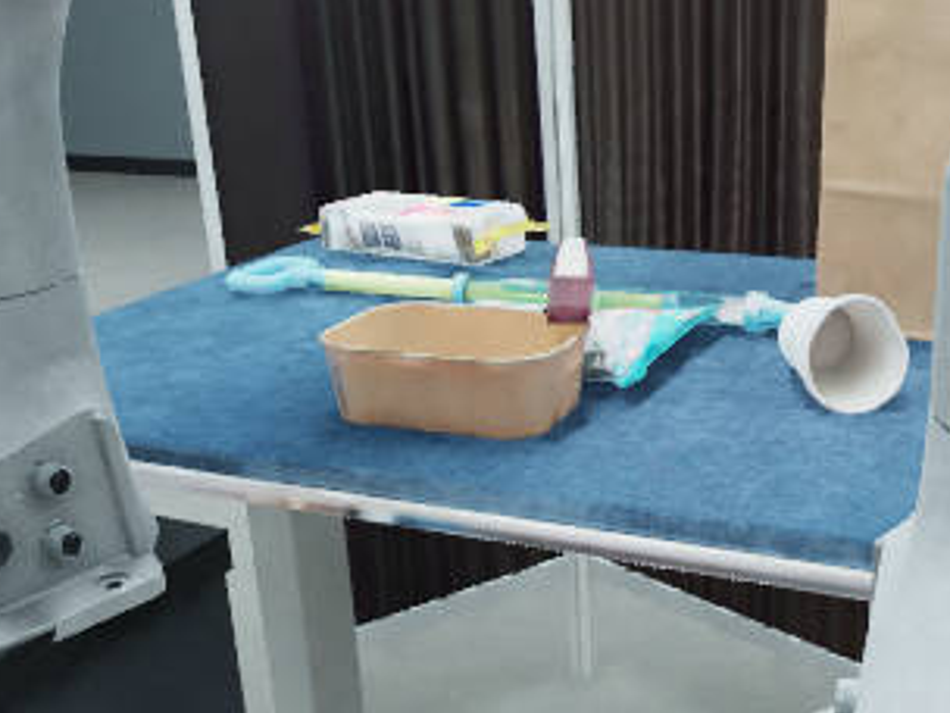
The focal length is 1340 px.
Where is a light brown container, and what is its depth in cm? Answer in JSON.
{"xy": [423, 339], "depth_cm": 95.2}
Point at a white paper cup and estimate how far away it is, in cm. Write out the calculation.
Location: (835, 358)
Opposite edges: (812, 297), (884, 401)
Span in the image = √((884 − 812)² + (401 − 297)²) = 126 px
True span ≈ 8.8 cm
Distance from the camera = focal length × true span ÷ span in the image = 1340 × 8.8 ÷ 126 = 93.6 cm
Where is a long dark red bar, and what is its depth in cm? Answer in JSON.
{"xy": [573, 292], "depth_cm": 90.6}
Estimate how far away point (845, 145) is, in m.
1.001
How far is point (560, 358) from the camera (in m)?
0.841
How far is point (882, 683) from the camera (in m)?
0.381
